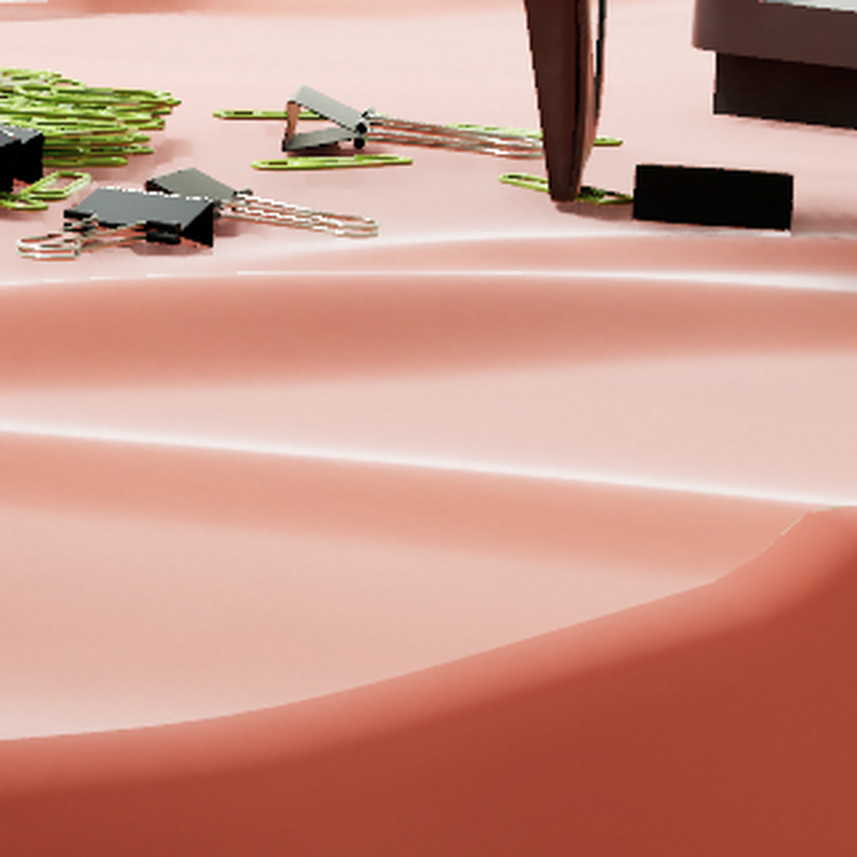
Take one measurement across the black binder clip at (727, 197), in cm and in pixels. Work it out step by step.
Real span ≈ 2.5 cm
Edges: (633, 192), (792, 202)
Span in the image = √((792 − 633)² + (202 − 192)²) = 159 px
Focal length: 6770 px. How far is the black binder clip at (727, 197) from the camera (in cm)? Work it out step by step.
Distance from the camera = focal length × real span / span in the image = 6770 × 2.5 / 159 = 106.4 cm
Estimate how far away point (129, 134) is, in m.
1.090
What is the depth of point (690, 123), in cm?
119.1
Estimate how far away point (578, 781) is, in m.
0.703
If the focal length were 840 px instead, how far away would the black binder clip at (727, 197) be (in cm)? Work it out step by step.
Distance from the camera = focal length × real span / span in the image = 840 × 2.5 / 159 = 13.2 cm
